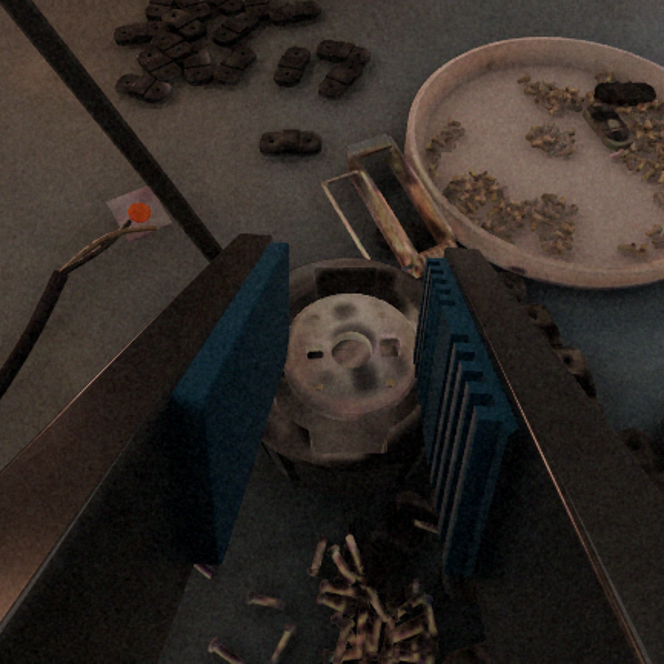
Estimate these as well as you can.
Can you estimate how wide the white disc located at (343, 394) actually is? Reply in plain English. Approximately 23 mm.
How far from the camera would you say the white disc located at (343, 394) is? Reply in plain English. Around 84 mm.
I want to know how far the white round tray located at (498, 112) is from the camera. Reply in plain English. About 191 mm from the camera.
